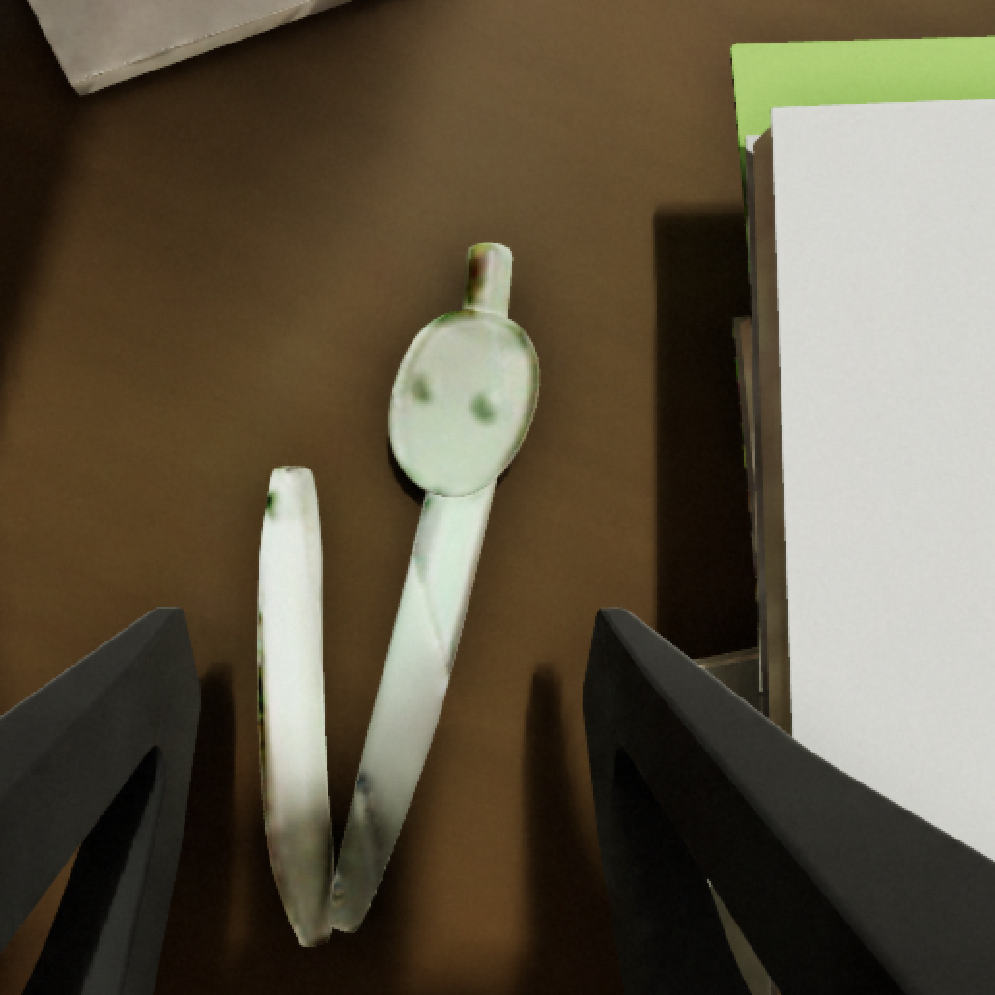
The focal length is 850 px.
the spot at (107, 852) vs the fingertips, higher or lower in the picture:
lower
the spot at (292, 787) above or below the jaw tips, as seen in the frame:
below
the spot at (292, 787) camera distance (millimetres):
122
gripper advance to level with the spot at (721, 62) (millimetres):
62
